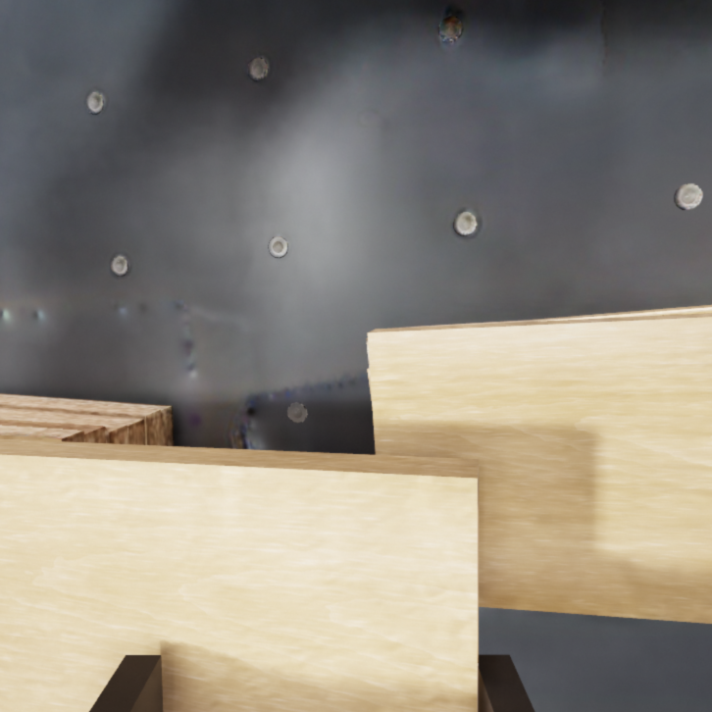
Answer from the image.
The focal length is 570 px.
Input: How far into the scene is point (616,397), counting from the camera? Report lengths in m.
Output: 0.163 m.
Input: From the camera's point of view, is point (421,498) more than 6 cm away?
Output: Yes.
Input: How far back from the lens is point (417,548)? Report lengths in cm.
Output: 10.3 cm.
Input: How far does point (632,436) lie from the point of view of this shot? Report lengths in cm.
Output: 16.4 cm.
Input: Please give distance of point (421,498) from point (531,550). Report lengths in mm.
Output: 92 mm.
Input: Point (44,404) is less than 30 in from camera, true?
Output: Yes.
